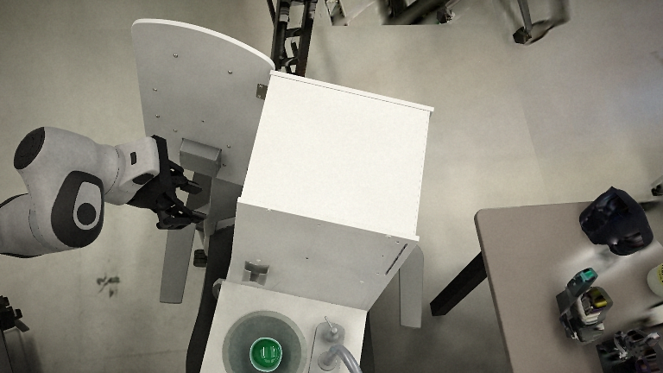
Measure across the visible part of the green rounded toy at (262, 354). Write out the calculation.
True size ≈ 6.1 cm
Edge pixels: (250, 354), (281, 354)
Size in the image = 281 - 250 = 31 px
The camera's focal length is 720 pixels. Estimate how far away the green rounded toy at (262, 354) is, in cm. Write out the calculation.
Depth = focal length × true size / size in the image = 720 × 6.1 / 31 = 141.7 cm
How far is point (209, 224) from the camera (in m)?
1.83
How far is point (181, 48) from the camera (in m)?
1.24
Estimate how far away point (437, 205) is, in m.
2.59
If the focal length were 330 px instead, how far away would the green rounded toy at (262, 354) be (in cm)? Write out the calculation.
Depth = focal length × true size / size in the image = 330 × 6.1 / 31 = 64.9 cm
